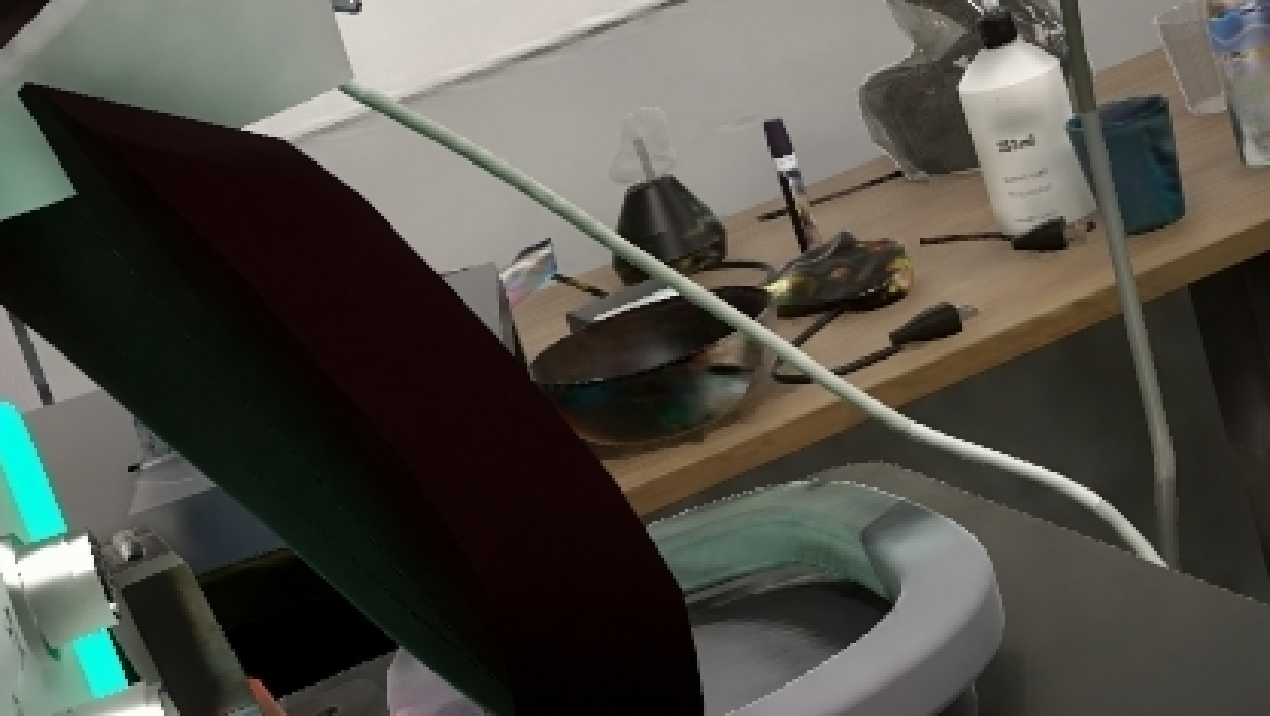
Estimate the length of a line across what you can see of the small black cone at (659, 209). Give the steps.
Real size ≈ 12.7 cm
Edges: (621, 138), (694, 274)
Apparent size = sqrt((694 - 621)^2 + (274 - 138)^2) = 154 px
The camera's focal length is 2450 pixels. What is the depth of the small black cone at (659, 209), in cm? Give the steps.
Distance from the camera = focal length * real size / apparent size = 2450 * 12.7 / 154 = 202.0 cm
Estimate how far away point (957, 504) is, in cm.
56.1
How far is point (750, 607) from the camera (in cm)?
50.9
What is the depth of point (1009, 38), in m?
1.752
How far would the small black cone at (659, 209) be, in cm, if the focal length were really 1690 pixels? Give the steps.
Distance from the camera = focal length * real size / apparent size = 1690 * 12.7 / 154 = 139.4 cm
